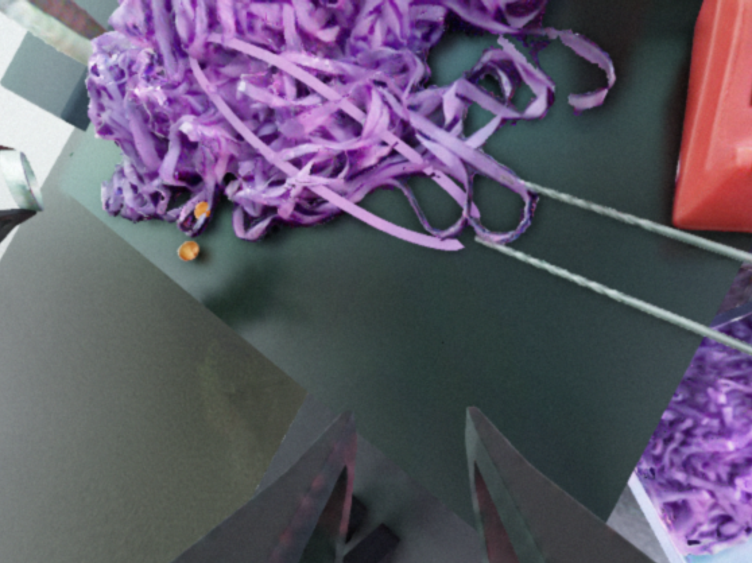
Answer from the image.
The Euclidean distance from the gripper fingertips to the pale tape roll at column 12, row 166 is 355mm.
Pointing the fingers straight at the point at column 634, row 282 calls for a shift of 136mm right and 3mm up.
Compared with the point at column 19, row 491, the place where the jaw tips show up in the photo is higher.
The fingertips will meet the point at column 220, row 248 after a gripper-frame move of 199mm left, 20mm down and 266mm forward.
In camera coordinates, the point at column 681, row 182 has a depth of 198mm.
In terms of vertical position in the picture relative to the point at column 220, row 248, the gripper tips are further down.
